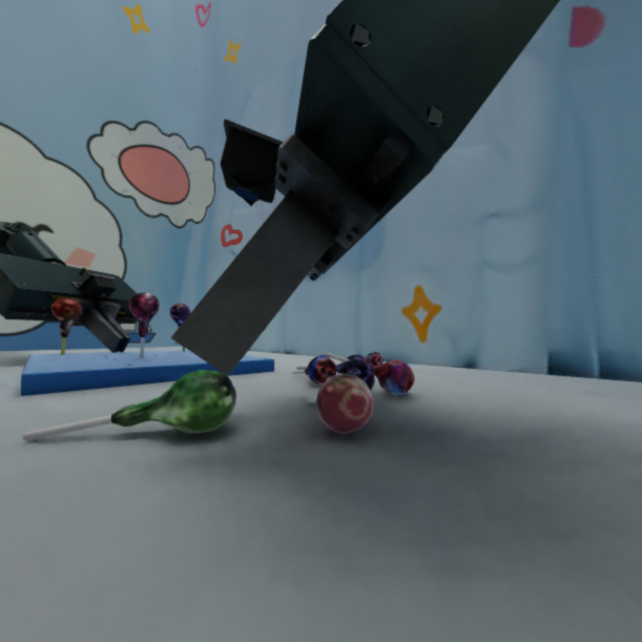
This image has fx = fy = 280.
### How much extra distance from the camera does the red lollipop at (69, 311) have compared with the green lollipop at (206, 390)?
21.8 centimetres

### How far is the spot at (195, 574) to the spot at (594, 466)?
13.2 centimetres

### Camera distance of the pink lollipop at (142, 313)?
30.7 centimetres

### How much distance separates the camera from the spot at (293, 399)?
19.2 centimetres

